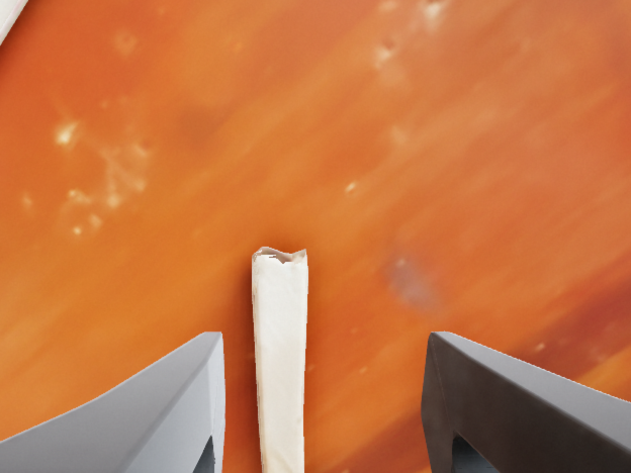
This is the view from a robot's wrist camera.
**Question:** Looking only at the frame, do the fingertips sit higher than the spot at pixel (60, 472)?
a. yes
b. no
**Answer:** a. yes

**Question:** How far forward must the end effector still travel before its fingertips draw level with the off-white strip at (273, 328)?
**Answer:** 2.2 cm

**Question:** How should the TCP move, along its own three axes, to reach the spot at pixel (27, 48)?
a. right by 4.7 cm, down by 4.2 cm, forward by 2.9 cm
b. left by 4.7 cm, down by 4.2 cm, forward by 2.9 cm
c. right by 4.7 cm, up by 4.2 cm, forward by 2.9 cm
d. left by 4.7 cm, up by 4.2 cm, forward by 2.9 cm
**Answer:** d. left by 4.7 cm, up by 4.2 cm, forward by 2.9 cm

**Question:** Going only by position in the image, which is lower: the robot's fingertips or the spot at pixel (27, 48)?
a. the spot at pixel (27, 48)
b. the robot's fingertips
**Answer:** b. the robot's fingertips

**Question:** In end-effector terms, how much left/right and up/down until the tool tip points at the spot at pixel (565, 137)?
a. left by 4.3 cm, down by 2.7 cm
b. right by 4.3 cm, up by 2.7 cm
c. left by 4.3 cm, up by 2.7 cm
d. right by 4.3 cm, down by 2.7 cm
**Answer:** b. right by 4.3 cm, up by 2.7 cm

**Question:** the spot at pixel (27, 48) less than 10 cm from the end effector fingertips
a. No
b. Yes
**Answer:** b. Yes

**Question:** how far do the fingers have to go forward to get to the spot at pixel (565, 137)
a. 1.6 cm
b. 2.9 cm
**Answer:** b. 2.9 cm

